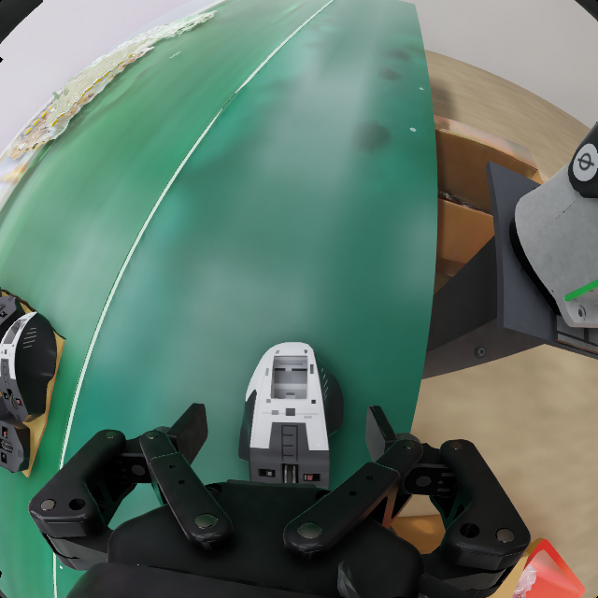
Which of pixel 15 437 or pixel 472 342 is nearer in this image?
pixel 15 437

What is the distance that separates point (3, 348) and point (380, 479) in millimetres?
331

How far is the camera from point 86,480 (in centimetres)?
6.5

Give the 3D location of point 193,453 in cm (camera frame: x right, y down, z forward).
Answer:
(-5.1, 7.6, 12.2)

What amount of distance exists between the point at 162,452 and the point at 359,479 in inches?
2.74

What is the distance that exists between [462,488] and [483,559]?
0.030 metres

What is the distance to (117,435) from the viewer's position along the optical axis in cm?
9.3

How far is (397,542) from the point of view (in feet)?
0.172

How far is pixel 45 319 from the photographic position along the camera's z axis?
8.90 inches

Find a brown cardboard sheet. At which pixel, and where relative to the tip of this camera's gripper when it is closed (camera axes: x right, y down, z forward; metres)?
(39, 426), offset (-0.260, 0.067, 0.037)

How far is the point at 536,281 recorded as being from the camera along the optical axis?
0.742ft

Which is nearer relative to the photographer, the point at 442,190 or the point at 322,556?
the point at 322,556

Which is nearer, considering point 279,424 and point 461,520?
point 461,520

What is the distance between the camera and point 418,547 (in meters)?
0.525

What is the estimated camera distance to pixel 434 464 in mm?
87

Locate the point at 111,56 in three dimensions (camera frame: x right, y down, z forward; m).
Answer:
(-0.442, -0.572, 0.410)

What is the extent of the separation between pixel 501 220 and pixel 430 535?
857mm

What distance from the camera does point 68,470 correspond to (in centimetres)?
6.4
